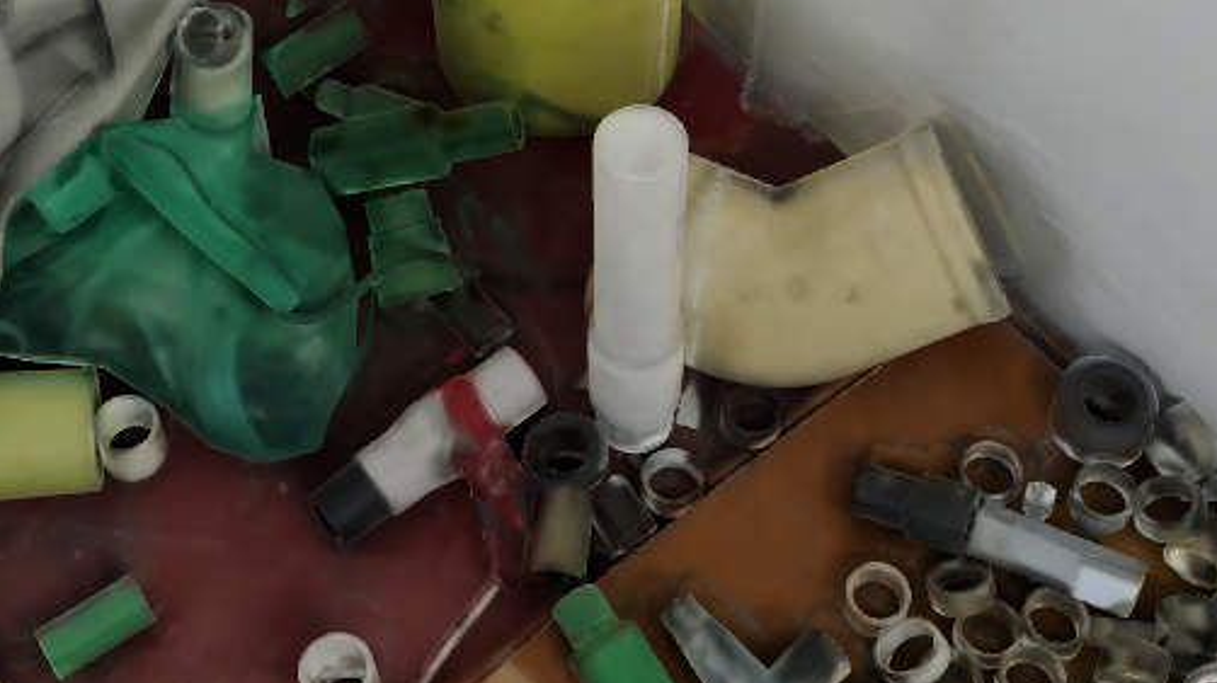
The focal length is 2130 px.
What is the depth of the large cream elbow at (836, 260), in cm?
83.2
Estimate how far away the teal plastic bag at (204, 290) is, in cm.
82.8
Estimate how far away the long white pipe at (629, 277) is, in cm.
76.8
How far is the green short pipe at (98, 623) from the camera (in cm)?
77.8
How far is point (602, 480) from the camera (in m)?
0.824
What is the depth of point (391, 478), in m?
0.819
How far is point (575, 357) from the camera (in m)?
0.879
